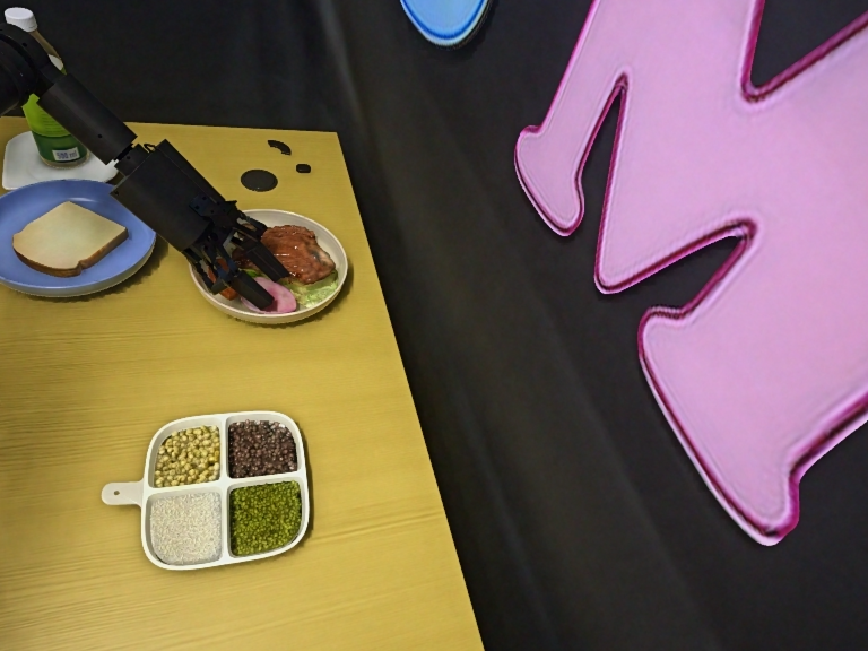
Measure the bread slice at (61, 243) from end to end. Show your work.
Physical size ~ 11.2 cm
Edge pixels: (28, 266), (102, 216)
Apparent size = sqrt((102 - 28)**2 + (266 - 216)**2) = 89 px
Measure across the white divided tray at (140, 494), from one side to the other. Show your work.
Physical size ~ 16.1 cm
Edge pixels: (194, 415), (215, 566)
Apparent size = sqrt((215 - 194)**2 + (566 - 415)**2) = 152 px
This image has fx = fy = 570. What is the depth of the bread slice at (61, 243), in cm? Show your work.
Depth = focal length * physical size / apparent size = 570 * 11.2 / 89 = 71.7 cm
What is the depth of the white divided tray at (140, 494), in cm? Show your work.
Depth = focal length * physical size / apparent size = 570 * 16.1 / 152 = 60.4 cm
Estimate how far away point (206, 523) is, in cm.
56.4
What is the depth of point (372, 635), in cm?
54.3
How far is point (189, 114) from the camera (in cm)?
137.0
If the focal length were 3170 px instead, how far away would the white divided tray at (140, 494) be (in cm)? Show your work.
Depth = focal length * physical size / apparent size = 3170 * 16.1 / 152 = 335.8 cm
